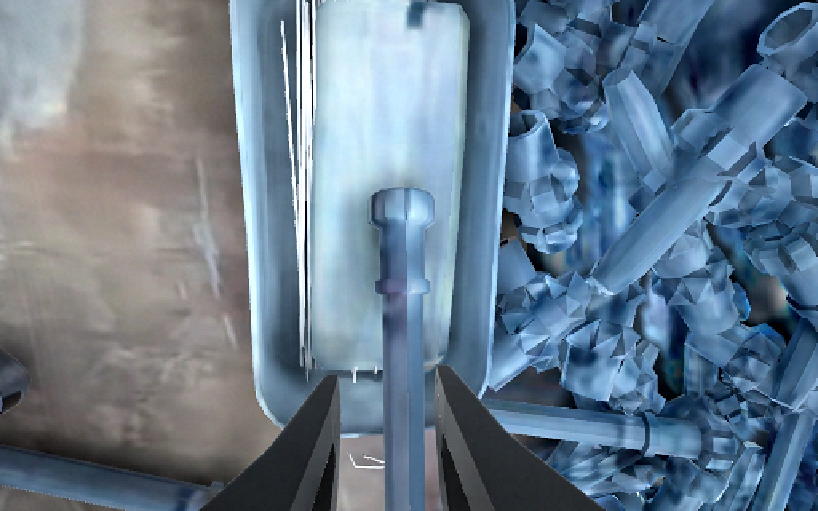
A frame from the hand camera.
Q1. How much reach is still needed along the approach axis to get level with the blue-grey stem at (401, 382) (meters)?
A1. approx. 0.008 m

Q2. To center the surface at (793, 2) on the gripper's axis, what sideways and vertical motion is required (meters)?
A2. 0.127 m right, then 0.077 m up

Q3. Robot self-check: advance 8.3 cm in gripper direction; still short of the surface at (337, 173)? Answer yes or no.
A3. no

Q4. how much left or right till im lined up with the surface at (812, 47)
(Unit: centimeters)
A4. 9.7 cm right

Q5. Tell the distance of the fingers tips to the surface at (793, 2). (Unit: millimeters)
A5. approx. 169 mm

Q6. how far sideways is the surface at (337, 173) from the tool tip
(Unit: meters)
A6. 0.012 m left

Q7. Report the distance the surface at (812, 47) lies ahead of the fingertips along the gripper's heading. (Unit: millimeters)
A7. approx. 31 mm

